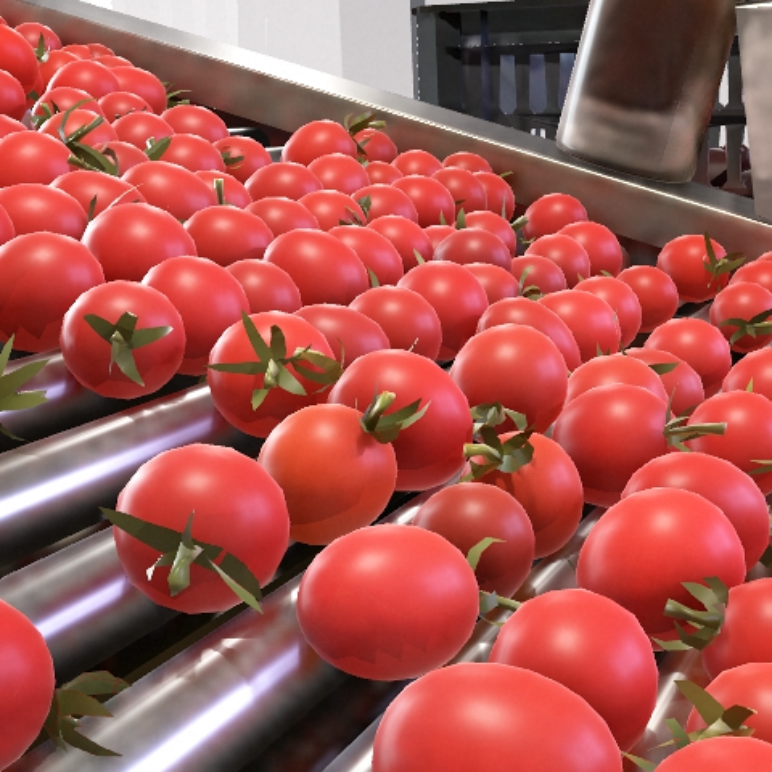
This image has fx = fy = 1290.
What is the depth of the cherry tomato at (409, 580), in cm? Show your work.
True span ≈ 2.3 cm
Edges: (409, 526), (409, 678)
Apparent span = 678 - 526 = 152 px
Depth = focal length * true span / apparent span = 1290 * 2.3 / 152 = 19.5 cm
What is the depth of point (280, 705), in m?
0.194
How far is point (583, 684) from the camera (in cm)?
18.0
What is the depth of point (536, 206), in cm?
52.7
